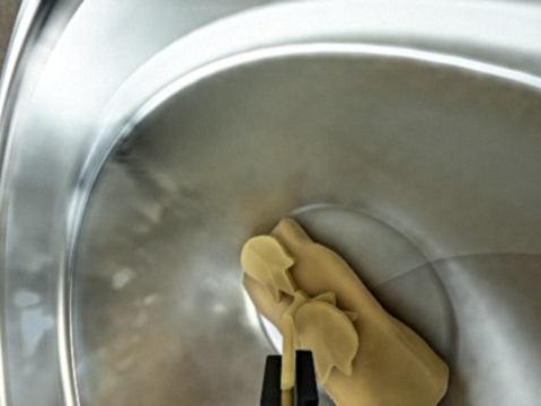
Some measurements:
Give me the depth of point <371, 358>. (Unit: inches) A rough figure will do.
Around 4 in.
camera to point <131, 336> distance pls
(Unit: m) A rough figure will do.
Somewhere near 0.15 m.
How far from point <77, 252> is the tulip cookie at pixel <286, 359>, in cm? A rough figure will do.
Best guess: 11 cm.
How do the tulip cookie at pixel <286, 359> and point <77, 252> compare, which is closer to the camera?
The tulip cookie at pixel <286, 359> is nearer the lens.
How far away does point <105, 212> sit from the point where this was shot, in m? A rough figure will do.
I'd estimate 0.12 m.
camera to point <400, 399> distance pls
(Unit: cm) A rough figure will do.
Depth: 11 cm.
